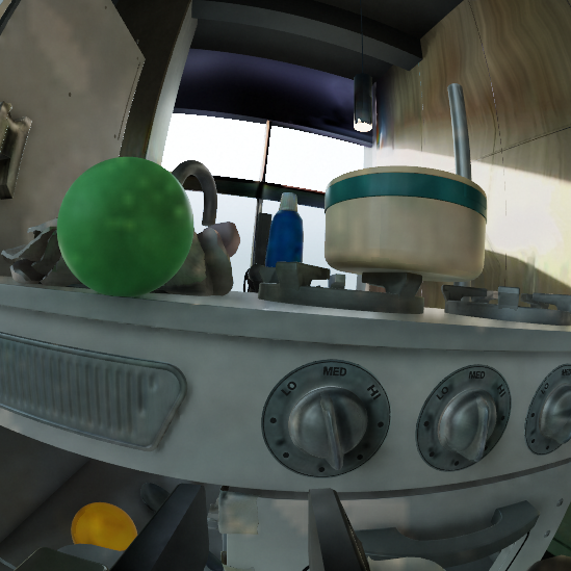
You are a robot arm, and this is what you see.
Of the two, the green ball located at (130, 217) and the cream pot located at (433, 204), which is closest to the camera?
the green ball

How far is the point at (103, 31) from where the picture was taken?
approximately 28.8 cm

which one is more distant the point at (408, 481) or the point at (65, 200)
the point at (408, 481)

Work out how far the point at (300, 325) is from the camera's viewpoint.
approximately 13.2 cm

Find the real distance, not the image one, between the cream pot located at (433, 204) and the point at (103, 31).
approximately 44.8 cm

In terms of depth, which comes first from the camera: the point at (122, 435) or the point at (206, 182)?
the point at (122, 435)

